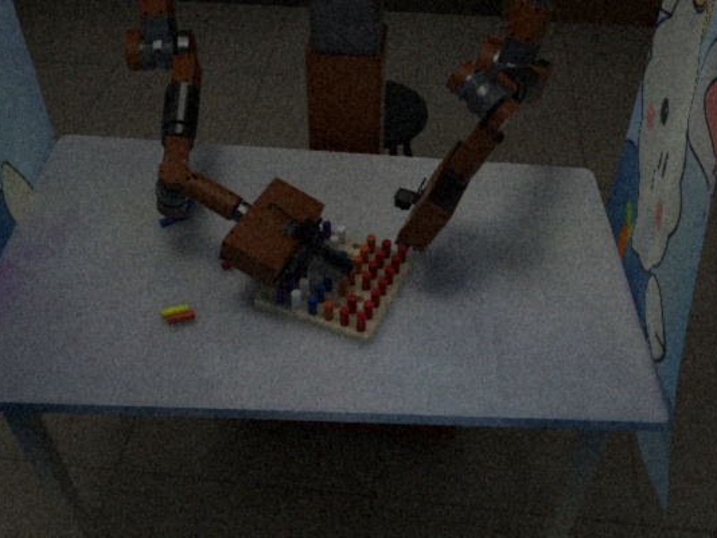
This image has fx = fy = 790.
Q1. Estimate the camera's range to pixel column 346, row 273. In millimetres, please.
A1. 1136 mm

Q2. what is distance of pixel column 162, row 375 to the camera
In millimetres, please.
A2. 1097 mm

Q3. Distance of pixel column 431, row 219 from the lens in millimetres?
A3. 1088 mm

